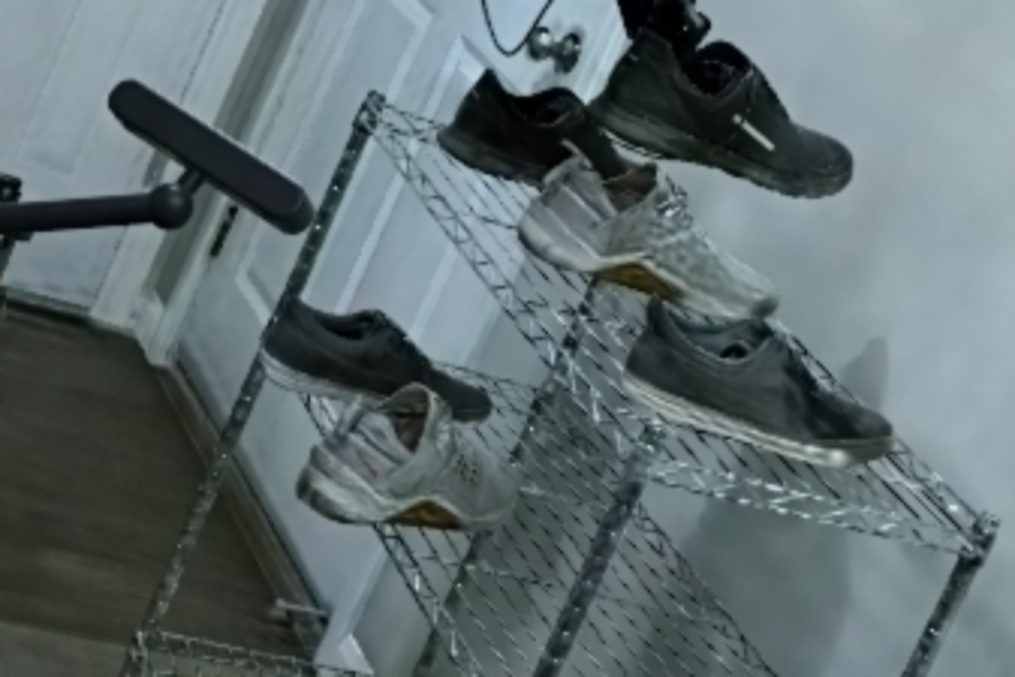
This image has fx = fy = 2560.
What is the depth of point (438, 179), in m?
3.747
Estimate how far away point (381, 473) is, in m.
2.544
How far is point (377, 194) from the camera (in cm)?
389.7
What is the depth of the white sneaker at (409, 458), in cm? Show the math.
True size ≈ 14.2 cm
Endpoints: (405, 525), (414, 385)
Size in the image = √((414 − 405)² + (525 − 385)²) = 140 px
Depth = focal length × true size ÷ size in the image = 2560 × 14.2 ÷ 140 = 259.7 cm
